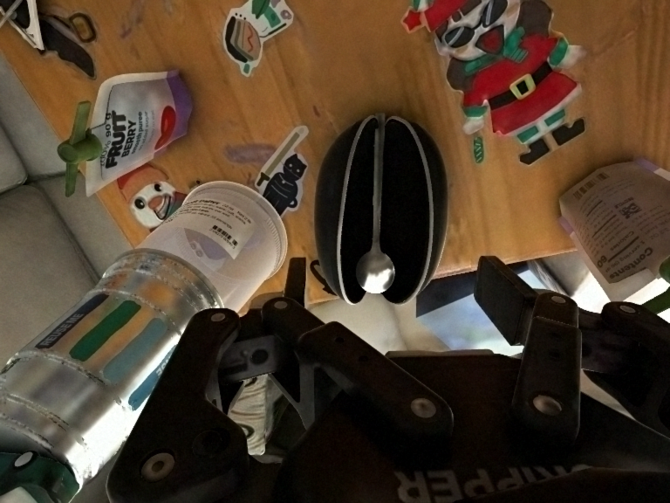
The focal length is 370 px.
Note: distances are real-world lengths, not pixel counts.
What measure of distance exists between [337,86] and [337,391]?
255 millimetres

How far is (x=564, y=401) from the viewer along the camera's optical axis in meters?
0.075

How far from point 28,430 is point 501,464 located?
19.0 centimetres

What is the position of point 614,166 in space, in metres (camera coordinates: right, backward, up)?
(0.210, -0.277, 0.064)

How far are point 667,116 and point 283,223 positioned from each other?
0.310 m

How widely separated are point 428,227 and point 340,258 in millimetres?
68

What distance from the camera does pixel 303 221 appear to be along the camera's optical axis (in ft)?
1.173

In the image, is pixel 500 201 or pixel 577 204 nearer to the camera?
pixel 577 204

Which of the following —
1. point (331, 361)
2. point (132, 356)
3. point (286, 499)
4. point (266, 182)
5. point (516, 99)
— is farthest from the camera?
point (266, 182)

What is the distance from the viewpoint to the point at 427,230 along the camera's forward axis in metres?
0.266

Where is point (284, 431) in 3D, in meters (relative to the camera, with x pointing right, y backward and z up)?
(-0.198, -1.461, -0.713)

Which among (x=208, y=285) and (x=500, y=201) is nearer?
(x=208, y=285)

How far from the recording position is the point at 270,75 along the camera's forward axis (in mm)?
299

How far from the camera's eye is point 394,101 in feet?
0.953

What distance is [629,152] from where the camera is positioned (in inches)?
10.88

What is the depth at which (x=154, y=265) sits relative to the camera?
0.245m

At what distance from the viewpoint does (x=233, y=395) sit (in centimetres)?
11.2
